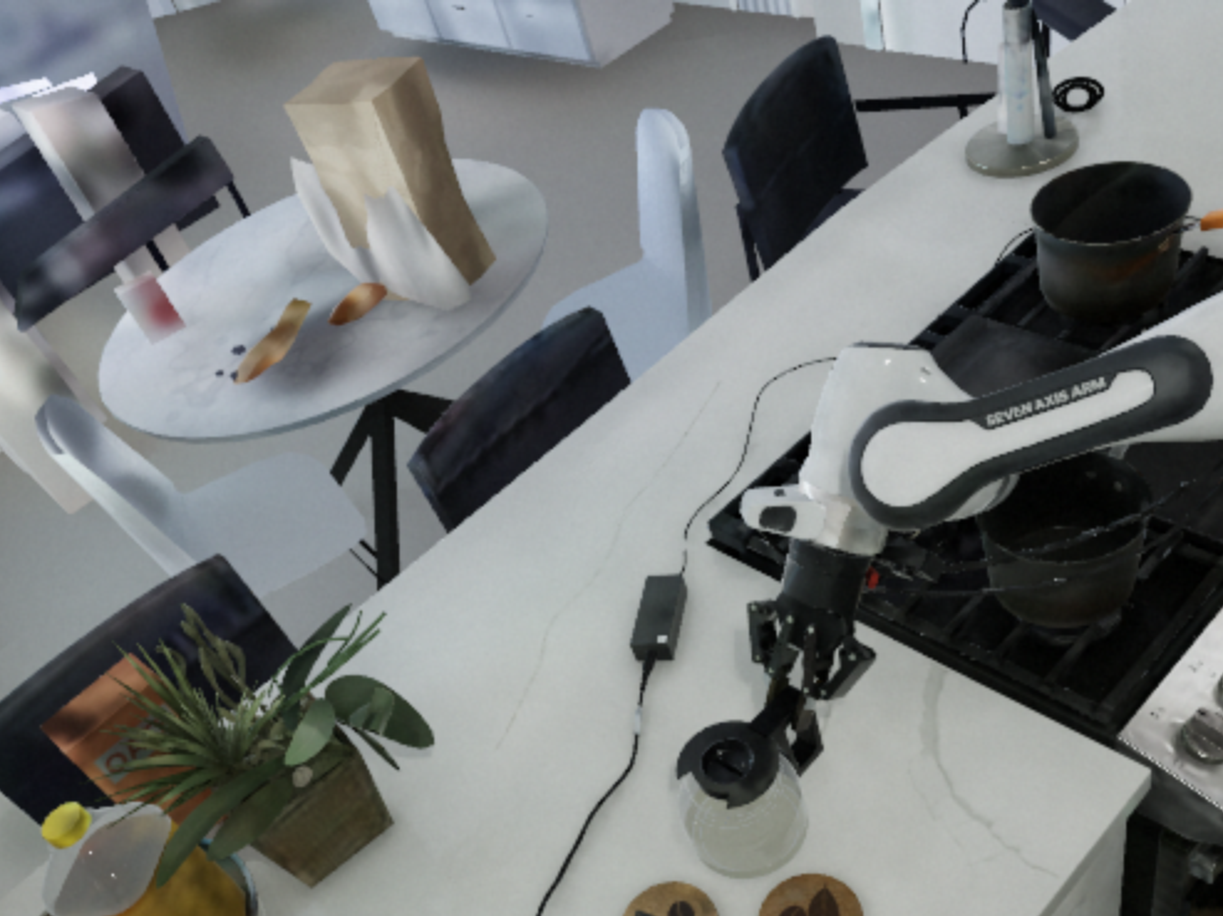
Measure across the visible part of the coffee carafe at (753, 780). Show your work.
Physical size ≈ 14.0 cm
Edge pixels: (724, 722), (793, 857)
Size in the image = √((793 − 724)² + (857 − 722)²) = 152 px
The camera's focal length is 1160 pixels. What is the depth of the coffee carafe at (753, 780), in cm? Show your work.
Depth = focal length × physical size / size in the image = 1160 × 14.0 / 152 = 106.8 cm
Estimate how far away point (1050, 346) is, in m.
1.512
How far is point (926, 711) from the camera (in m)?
1.206
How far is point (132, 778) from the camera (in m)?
1.247
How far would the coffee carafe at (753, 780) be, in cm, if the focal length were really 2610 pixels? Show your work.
Depth = focal length × physical size / size in the image = 2610 × 14.0 / 152 = 240.4 cm
